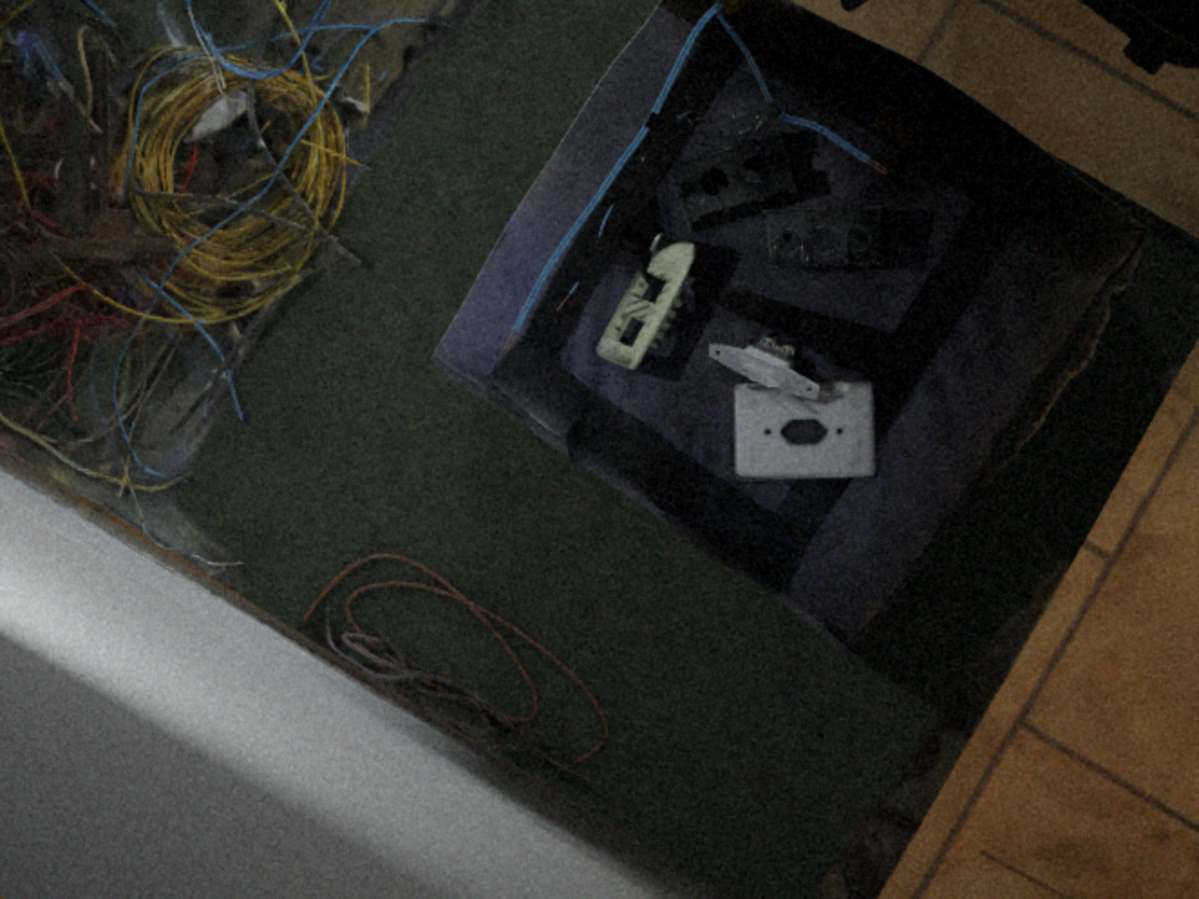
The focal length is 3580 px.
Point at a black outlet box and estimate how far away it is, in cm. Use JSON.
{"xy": [807, 227], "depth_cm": 299.3}
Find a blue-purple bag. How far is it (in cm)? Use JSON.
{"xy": [961, 261], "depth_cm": 303.8}
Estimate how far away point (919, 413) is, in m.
3.034
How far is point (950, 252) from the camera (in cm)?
303.9
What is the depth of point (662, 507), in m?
3.057
